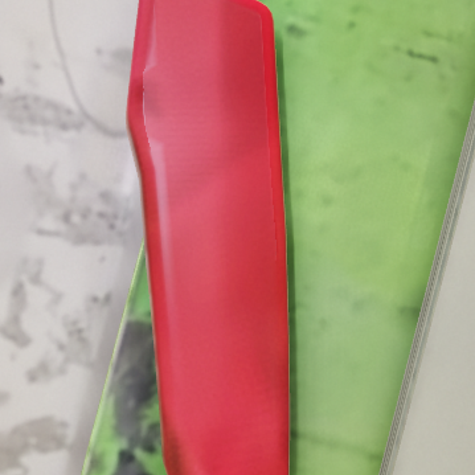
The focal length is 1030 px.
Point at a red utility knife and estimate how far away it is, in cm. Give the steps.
Location: (205, 297)
Edges: (155, 357), (289, 349)
Span in the image = sqrt((289 - 155)^2 + (357 - 349)^2) = 134 px
True span ≈ 2.9 cm
Distance from the camera = focal length * true span / span in the image = 1030 * 2.9 / 134 = 22.3 cm
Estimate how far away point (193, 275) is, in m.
0.22
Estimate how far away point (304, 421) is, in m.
0.24
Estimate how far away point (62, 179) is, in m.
0.25
